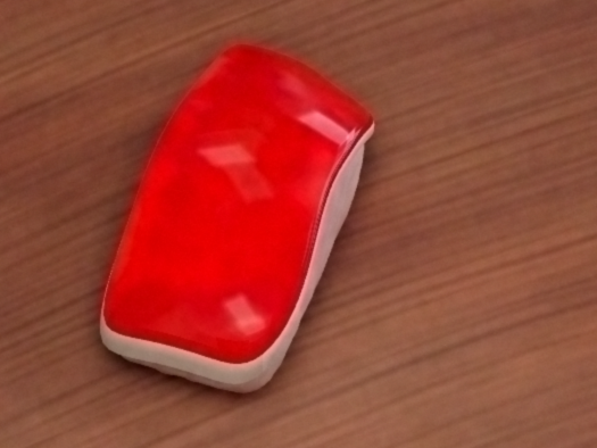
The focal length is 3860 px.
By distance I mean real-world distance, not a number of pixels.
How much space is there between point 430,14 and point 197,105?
66 mm

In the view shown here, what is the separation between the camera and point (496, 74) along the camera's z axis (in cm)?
63.3

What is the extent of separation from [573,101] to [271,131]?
6.6cm

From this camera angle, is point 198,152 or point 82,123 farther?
point 82,123

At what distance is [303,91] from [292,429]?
0.054m

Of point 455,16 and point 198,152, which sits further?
point 455,16

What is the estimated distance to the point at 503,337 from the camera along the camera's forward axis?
0.597 metres

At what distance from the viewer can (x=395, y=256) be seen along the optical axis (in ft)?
1.991

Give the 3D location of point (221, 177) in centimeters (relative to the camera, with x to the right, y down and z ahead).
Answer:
(-1.2, -0.7, 58.0)

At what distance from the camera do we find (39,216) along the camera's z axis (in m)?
0.609

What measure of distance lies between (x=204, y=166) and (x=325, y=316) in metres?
0.034

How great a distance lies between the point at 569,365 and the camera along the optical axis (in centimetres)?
59.4

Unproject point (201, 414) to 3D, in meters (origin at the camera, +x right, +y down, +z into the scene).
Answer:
(-0.015, 0.029, 0.585)

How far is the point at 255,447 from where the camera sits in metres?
0.581

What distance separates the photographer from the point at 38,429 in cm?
58.2

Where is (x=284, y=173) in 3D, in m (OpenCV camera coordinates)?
(-0.002, -0.008, 0.582)

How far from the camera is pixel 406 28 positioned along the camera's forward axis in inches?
25.15

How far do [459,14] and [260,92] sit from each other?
0.060 meters

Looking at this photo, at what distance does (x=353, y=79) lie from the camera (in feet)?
2.070
